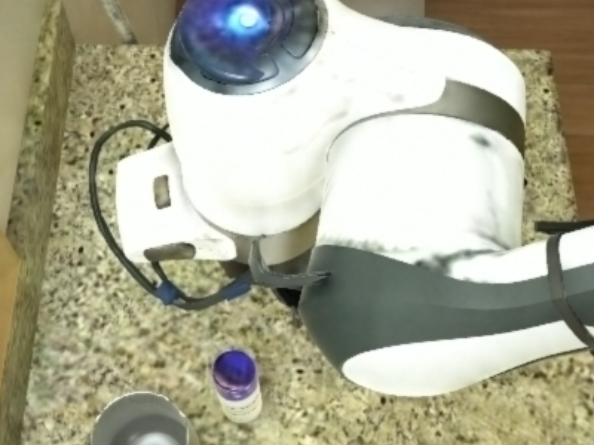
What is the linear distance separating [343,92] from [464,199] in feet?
0.23

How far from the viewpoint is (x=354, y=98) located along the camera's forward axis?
37.1 cm

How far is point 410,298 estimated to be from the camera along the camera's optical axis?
1.100ft

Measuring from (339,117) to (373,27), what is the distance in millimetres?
43

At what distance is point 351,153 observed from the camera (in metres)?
0.39

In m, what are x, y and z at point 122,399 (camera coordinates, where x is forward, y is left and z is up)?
(0.666, 0.142, -0.144)

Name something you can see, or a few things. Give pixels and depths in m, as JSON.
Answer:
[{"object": "small white bottle", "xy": [245, 410], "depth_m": 0.719}, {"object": "silver cup", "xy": [161, 439], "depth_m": 0.742}]

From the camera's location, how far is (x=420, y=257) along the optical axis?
0.34 metres

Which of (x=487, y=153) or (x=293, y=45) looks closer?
(x=293, y=45)

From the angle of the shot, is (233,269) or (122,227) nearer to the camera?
(122,227)

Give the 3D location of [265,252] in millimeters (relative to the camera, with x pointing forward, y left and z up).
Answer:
(480, 19, -18)

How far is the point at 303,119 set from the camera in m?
0.37

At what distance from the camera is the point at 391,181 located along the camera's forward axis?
363mm

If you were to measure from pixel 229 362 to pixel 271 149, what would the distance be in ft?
1.09

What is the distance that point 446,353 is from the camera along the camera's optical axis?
344 millimetres

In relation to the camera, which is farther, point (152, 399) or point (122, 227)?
point (152, 399)

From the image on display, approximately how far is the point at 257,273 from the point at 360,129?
0.269 feet

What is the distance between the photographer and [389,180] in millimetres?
364
